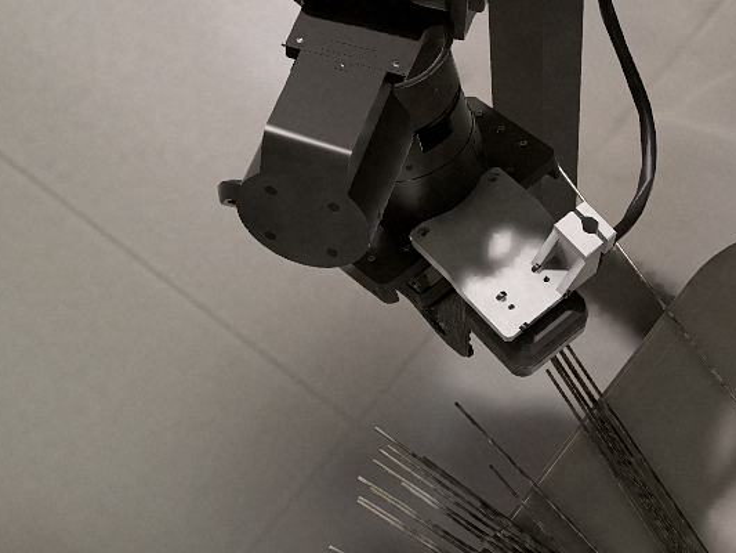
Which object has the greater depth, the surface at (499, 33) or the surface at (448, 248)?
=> the surface at (499, 33)
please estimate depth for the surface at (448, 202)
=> 103 cm
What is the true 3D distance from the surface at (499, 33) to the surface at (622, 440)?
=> 40 cm
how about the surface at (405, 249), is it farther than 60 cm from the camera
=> yes
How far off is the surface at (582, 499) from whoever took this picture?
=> 115 cm
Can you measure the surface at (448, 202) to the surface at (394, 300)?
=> 5 cm
